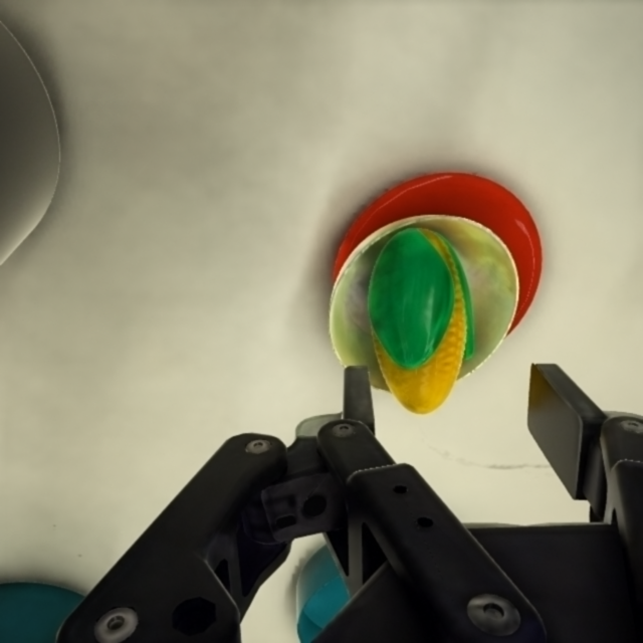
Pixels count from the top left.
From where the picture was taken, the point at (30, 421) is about 11.1 in away.
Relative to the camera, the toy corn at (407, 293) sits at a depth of 8.5 in.
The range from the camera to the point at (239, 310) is 10.5 in.
